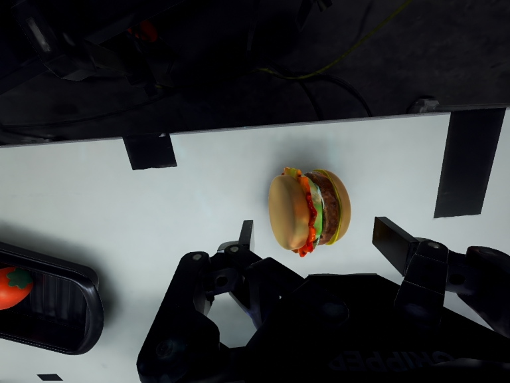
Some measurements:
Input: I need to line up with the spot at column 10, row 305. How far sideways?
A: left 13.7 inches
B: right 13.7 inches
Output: A
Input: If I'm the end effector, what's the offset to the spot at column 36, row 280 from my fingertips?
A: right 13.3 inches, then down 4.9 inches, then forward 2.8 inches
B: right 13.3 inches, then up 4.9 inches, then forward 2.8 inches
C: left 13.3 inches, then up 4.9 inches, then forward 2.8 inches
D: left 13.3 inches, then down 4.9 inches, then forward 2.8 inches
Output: D
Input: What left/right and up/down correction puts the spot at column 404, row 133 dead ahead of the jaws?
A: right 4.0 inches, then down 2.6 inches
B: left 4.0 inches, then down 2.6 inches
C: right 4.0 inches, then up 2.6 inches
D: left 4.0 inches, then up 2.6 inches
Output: C
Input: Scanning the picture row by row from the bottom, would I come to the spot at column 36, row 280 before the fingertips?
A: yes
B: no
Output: A
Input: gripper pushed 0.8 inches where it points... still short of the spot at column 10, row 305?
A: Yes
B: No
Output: A
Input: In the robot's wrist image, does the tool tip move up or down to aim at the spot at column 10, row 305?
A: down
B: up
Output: A
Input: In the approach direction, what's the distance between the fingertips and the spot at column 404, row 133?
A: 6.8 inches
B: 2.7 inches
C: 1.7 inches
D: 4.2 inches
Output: B
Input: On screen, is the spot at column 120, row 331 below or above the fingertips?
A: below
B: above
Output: A
